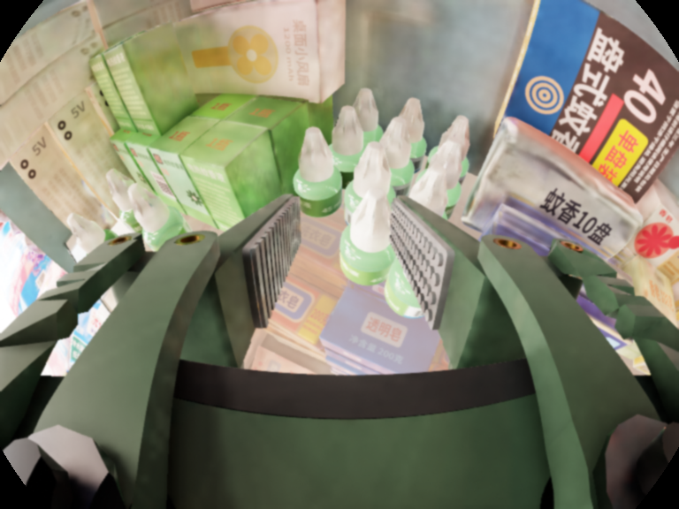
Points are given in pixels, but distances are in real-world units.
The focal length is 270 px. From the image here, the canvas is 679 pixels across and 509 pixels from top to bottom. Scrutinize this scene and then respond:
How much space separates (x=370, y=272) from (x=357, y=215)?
0.042 meters

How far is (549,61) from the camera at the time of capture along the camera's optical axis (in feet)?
0.341

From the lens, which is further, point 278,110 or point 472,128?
point 472,128

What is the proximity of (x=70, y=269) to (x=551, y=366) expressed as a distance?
1.470 ft

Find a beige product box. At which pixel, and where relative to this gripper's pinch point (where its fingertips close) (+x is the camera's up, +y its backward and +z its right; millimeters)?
(52, 189), offset (46, -23, -273)

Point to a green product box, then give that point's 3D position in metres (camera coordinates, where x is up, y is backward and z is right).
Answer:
[152, 181], at (0.071, -0.210, -0.181)

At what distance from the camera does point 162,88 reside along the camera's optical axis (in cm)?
14.5

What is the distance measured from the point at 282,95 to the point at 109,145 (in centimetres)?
19.2

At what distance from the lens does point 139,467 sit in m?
0.009

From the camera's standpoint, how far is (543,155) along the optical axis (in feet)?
0.439

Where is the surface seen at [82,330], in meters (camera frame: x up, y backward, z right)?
(-0.151, -0.348, -0.514)

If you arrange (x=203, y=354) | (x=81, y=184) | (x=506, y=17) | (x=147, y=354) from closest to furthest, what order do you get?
1. (x=147, y=354)
2. (x=203, y=354)
3. (x=506, y=17)
4. (x=81, y=184)

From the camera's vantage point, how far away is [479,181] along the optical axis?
181 millimetres

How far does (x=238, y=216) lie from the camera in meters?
0.183

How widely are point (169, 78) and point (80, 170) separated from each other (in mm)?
138

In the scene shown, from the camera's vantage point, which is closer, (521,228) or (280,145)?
(521,228)

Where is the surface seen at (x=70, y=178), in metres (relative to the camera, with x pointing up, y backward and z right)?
(0.073, -0.159, -0.261)

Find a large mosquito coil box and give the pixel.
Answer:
(557, 85)

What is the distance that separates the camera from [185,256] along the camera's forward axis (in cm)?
3.7

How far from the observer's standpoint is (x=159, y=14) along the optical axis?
0.498 ft
